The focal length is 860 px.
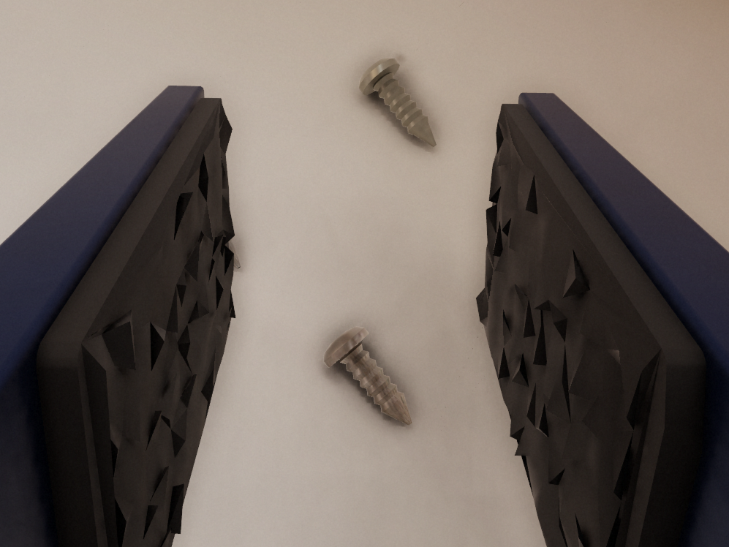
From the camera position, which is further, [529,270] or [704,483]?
[529,270]

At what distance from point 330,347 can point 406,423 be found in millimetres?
14

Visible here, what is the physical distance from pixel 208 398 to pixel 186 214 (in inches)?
0.81

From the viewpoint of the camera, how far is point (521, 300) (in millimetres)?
73

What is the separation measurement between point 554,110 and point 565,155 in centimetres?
1.3

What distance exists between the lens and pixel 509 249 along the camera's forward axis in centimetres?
8.0

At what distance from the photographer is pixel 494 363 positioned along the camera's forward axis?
0.283ft

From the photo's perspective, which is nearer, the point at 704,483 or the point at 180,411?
the point at 704,483

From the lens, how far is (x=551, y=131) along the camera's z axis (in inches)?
2.93

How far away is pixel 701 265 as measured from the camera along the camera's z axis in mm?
49

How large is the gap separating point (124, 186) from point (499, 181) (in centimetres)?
4.0

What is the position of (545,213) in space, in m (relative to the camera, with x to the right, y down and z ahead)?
(0.014, -0.005, 0.065)

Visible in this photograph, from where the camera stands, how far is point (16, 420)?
0.039 m

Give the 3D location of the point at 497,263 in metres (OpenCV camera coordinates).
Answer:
(0.013, -0.001, 0.083)

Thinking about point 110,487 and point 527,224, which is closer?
point 110,487

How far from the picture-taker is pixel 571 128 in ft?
0.246

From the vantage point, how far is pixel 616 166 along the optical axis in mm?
66
